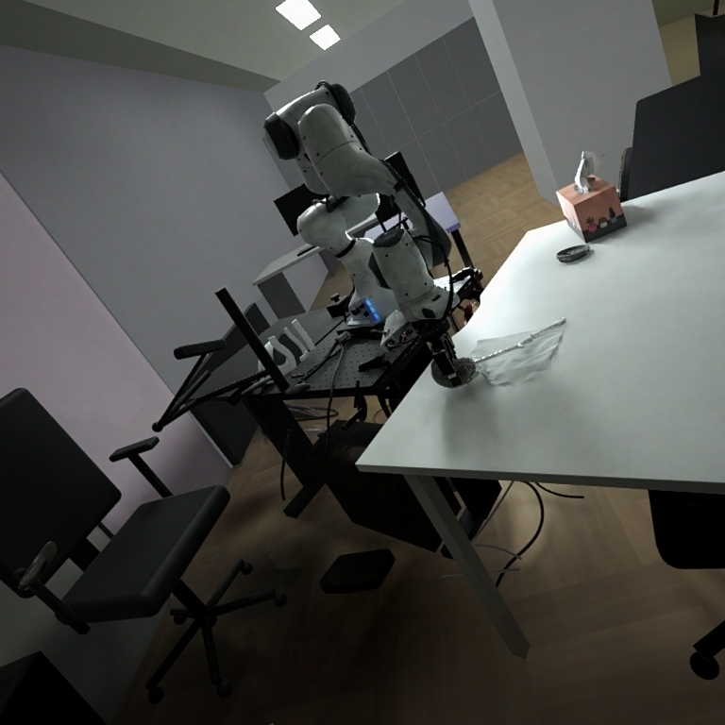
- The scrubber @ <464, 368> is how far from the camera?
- 107 cm or so.
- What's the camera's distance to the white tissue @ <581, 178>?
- That's 141 cm.
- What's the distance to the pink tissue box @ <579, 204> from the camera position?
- It's roughly 139 cm from the lens.
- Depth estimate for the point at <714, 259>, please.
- 104 cm, roughly.
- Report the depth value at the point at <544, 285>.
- Its depth is about 134 cm.
